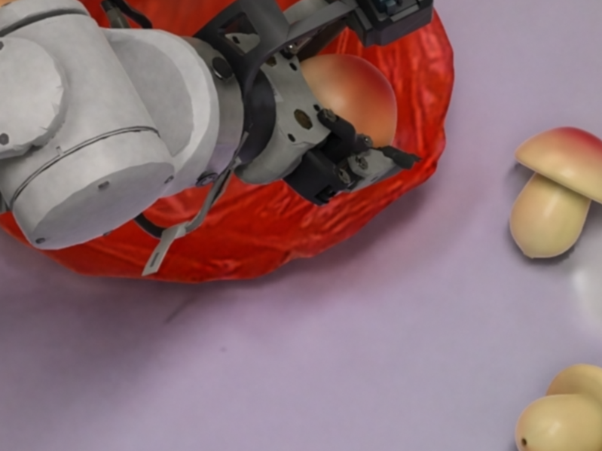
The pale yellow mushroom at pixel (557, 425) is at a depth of 1240 millimeters.
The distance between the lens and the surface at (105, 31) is 1094 millimeters.
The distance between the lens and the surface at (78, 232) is 1046 millimeters.
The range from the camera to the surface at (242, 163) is 1155 millimeters.
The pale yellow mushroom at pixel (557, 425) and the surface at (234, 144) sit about 262 millimeters from each other.
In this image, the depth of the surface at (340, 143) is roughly 1186 millimeters.
